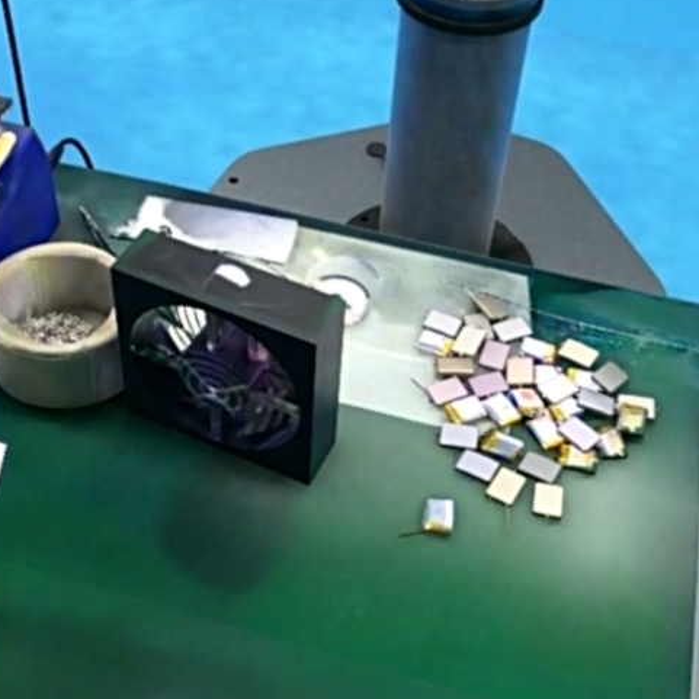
**How much distance separates the camera from the black fan @ x=273, y=384? Reply in plain English.**
The black fan @ x=273, y=384 lies at roughly 726 mm from the camera.

**Is the surface at x=60, y=276 more than 2000 mm from where the picture was taken? Yes or no?**
No

**Quick one: depth of the surface at x=664, y=522? Reply in plain English.**
Measured from the camera, the surface at x=664, y=522 is 751 mm away.

**the depth at the surface at x=577, y=151? Reply in plain English.**
The surface at x=577, y=151 sits 2185 mm from the camera.

**Can you measure the black fan @ x=273, y=384 to the surface at x=664, y=522? Reply in plain English.**
The distance separating the black fan @ x=273, y=384 and the surface at x=664, y=522 is roughly 248 mm.

**Which is closer to where the photo was taken from, the surface at x=122, y=54 or the surface at x=58, y=628? Reply in plain English.**
Of the surface at x=122, y=54 and the surface at x=58, y=628, the lower depth value goes to the surface at x=58, y=628.

**Judging from the image, how far is the surface at x=122, y=54 from the surface at x=577, y=151? Reply in plain English.**
The direct distance between the surface at x=122, y=54 and the surface at x=577, y=151 works out to 859 mm.

**Depth to the surface at x=179, y=589, please. Reply in plain English.**
Relative to the camera, the surface at x=179, y=589 sits at a depth of 701 mm.

